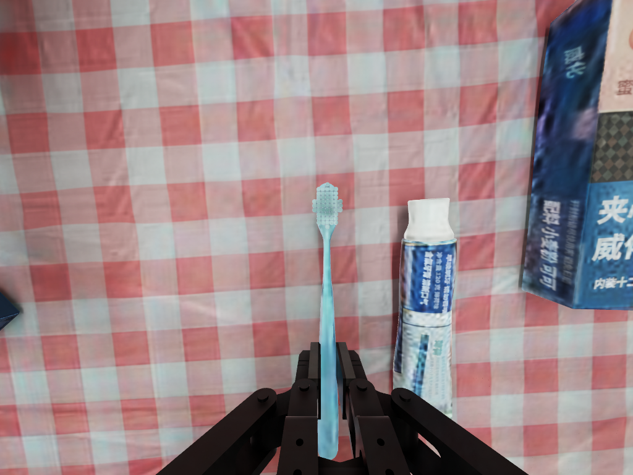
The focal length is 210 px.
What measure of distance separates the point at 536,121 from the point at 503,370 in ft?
0.70

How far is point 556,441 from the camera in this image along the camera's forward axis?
194mm

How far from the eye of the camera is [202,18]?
0.17 meters

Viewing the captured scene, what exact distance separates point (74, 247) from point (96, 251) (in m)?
0.02

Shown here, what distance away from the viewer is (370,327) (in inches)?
7.28

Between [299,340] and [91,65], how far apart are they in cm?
27.8

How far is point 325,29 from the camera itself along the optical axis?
167 millimetres

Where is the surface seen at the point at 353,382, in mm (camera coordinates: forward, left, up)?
(104, -18, -71)

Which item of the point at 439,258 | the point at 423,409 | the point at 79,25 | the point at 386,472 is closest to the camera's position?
the point at 386,472

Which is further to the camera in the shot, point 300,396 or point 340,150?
point 340,150

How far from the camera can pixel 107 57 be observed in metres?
0.17

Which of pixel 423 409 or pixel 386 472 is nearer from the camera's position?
pixel 386 472

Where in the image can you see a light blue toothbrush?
(328, 449)

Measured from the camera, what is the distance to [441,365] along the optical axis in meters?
0.17

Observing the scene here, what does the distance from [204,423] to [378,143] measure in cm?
28.6

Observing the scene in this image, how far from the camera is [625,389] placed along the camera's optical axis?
19.1 cm

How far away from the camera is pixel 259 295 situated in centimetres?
18.2

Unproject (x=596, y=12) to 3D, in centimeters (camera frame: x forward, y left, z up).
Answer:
(13.6, -17.9, 14.4)
